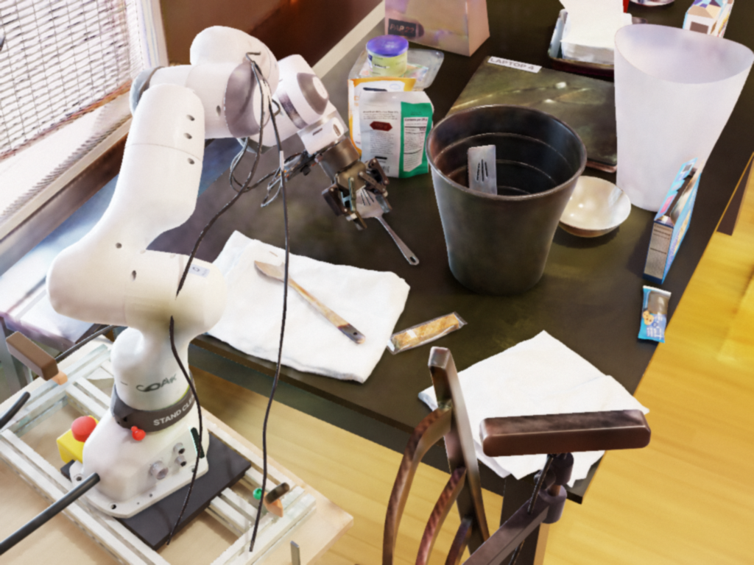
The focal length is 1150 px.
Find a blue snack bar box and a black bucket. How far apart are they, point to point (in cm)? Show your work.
Blue snack bar box: at (670, 224), depth: about 204.9 cm
Black bucket: at (499, 249), depth: about 201.3 cm
Gap across the image: about 31.1 cm
Depth gap = 204.9 - 201.3 = 3.6 cm
Distance = sqrt(gap across the image^2 + depth gap^2) = sqrt(31.1^2 + 3.6^2) = 31.3 cm
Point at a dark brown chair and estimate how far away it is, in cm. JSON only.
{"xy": [428, 431], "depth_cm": 160.0}
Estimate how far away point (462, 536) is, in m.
1.768
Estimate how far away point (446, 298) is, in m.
2.116
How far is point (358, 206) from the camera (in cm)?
229.3
